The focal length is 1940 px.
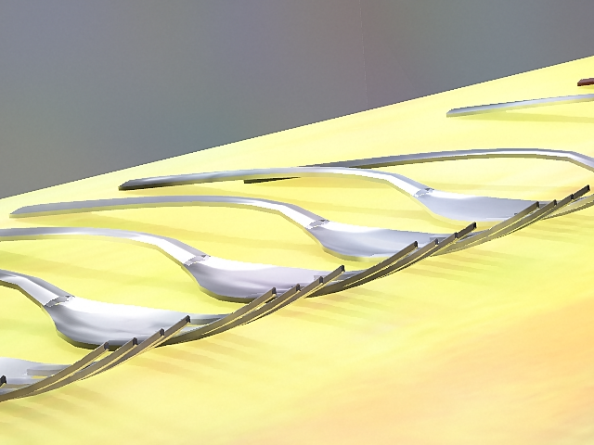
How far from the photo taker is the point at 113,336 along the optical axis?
1.252 feet

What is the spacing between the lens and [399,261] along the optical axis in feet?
1.25

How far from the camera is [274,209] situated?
46.1cm

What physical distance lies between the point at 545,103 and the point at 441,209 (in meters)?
0.15

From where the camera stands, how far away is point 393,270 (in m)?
0.38

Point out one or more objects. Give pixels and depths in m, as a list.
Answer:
- fork [329,241]: 0.448 m

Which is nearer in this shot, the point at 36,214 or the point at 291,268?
the point at 291,268

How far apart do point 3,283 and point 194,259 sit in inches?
1.78

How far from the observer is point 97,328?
1.274 feet

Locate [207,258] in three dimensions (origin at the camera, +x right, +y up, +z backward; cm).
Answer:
(-2.0, -0.8, -43.1)

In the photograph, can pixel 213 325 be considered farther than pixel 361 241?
No

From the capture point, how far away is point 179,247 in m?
0.43

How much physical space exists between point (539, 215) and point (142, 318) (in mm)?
86

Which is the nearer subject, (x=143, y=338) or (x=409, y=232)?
(x=143, y=338)

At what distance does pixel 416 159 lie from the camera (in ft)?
1.71

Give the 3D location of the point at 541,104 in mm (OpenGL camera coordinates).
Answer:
(78, 38, -615)

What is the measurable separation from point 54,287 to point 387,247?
82 millimetres

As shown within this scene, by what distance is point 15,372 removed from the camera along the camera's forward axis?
0.36m
